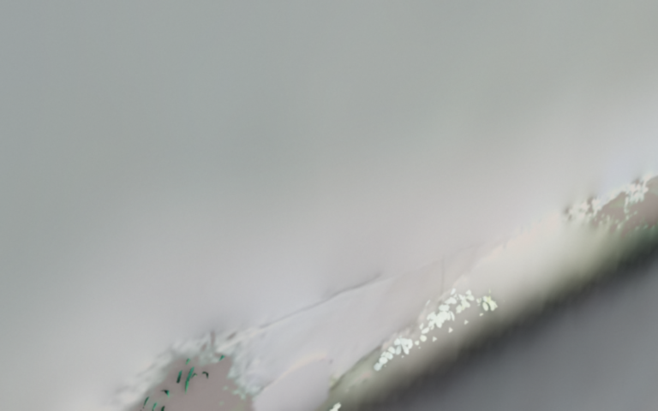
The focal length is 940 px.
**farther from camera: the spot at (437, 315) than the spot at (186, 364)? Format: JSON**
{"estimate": true}

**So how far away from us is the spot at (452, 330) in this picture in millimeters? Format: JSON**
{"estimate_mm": 1184}

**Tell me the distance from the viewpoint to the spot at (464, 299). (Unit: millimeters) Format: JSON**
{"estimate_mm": 1175}

